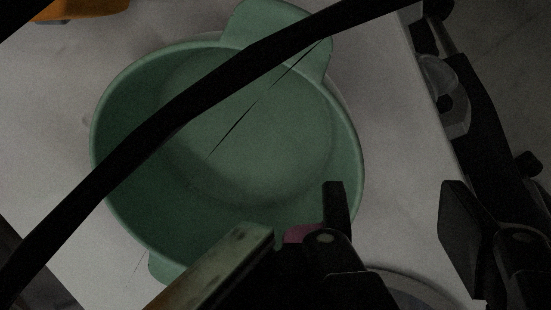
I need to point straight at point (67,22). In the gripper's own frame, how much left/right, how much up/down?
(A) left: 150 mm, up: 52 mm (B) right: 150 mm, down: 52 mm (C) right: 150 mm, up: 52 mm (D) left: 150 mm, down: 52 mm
(A)
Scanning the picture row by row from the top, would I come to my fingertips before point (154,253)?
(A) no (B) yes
(B)
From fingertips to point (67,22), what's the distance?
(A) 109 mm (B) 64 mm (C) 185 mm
(C)
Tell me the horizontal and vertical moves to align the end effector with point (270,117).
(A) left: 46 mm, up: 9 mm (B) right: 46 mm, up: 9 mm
(A)
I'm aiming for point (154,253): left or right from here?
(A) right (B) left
(B)
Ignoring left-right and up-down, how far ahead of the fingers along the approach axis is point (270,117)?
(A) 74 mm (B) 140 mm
(A)
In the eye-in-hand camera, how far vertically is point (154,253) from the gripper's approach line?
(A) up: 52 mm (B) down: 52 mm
(B)
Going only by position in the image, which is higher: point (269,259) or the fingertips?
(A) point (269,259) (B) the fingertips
(B)
